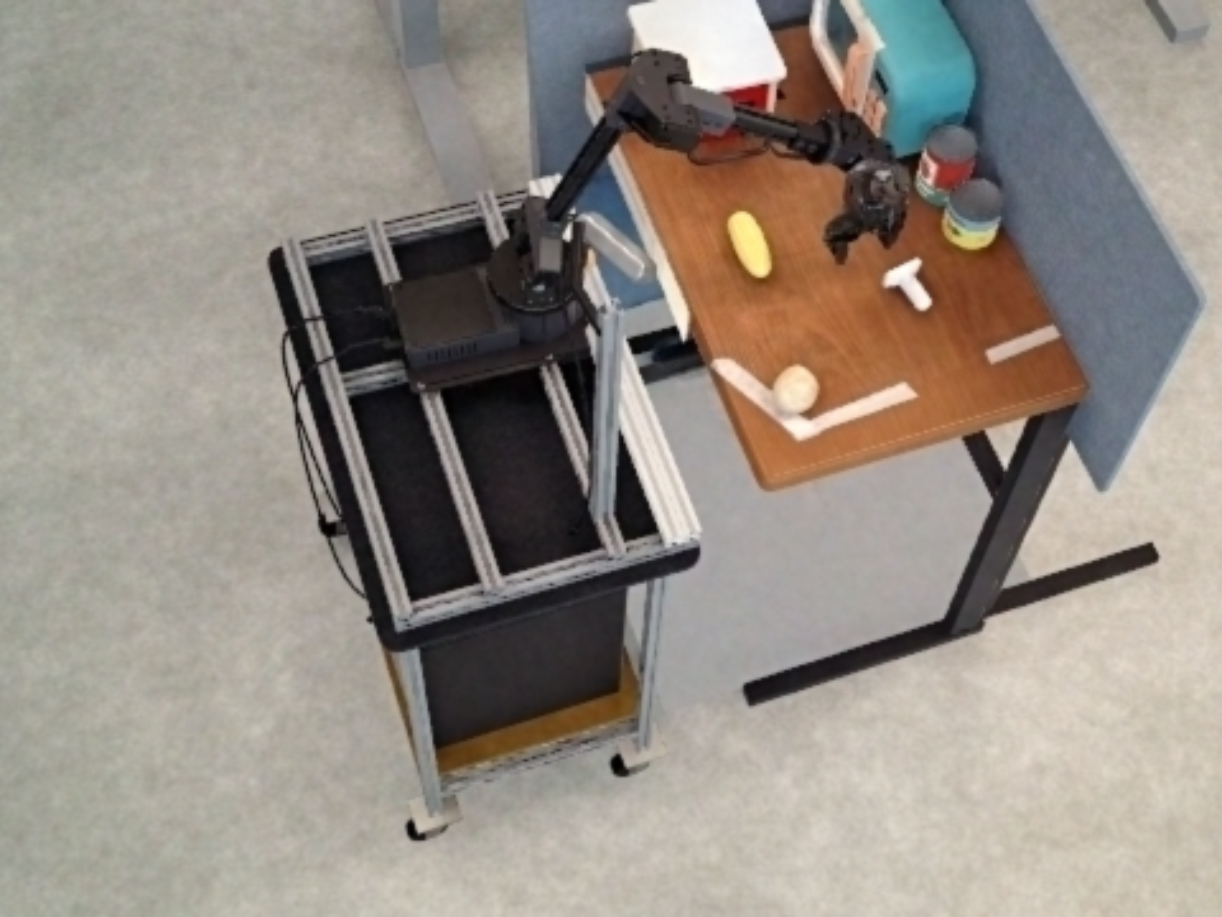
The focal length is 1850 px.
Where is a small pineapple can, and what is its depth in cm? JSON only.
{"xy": [968, 230], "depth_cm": 211.6}
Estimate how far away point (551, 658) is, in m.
2.180
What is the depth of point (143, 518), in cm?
260.6
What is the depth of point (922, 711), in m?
2.563
